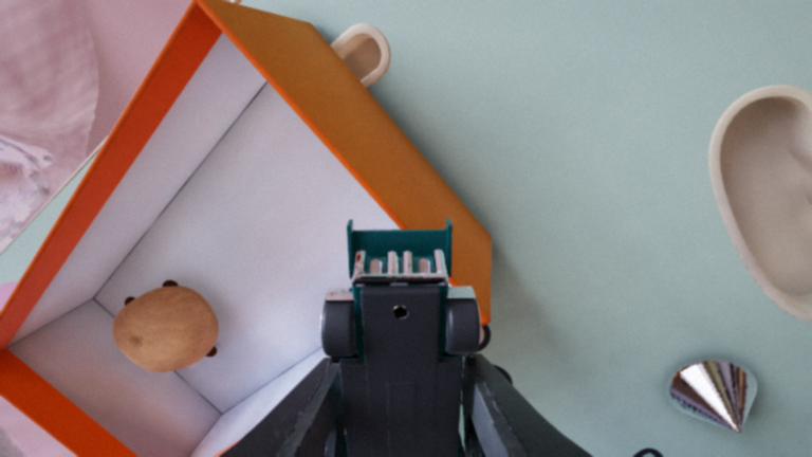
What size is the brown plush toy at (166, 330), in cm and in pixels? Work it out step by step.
True size ≈ 4.9 cm
Opposite edges: (150, 291), (181, 367)
Size in the image = sqrt((181 - 150)^2 + (367 - 291)^2) = 82 px
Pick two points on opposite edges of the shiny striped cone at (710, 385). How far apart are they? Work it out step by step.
True size ≈ 3.2 cm
Opposite edges: (699, 418), (722, 356)
Size in the image = sqrt((722 - 699)^2 + (418 - 356)^2) = 66 px
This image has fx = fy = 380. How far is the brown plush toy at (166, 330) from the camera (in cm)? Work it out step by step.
Distance from the camera = focal length * true size / size in the image = 380 * 4.9 / 82 = 22.7 cm
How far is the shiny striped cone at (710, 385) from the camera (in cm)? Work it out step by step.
Distance from the camera = focal length * true size / size in the image = 380 * 3.2 / 66 = 18.4 cm
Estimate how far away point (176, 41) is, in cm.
10.7
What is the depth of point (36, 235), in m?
0.254
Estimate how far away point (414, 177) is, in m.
0.148
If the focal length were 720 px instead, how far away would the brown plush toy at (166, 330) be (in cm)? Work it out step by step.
Distance from the camera = focal length * true size / size in the image = 720 * 4.9 / 82 = 43.0 cm
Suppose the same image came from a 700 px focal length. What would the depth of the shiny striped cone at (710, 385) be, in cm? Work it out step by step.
Distance from the camera = focal length * true size / size in the image = 700 * 3.2 / 66 = 33.9 cm
